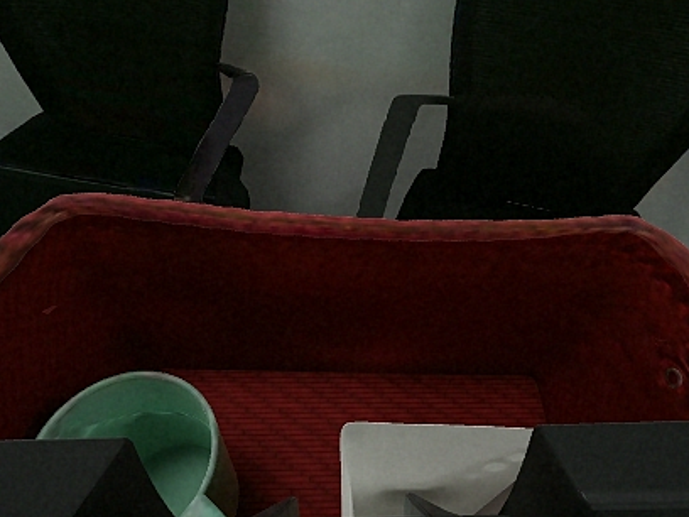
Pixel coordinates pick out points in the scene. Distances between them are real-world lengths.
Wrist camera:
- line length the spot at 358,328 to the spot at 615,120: 63.0 centimeters
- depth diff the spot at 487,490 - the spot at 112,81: -60.8 centimeters
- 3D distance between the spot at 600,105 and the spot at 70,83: 89.7 centimeters
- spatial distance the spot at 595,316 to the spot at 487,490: 15.2 centimeters
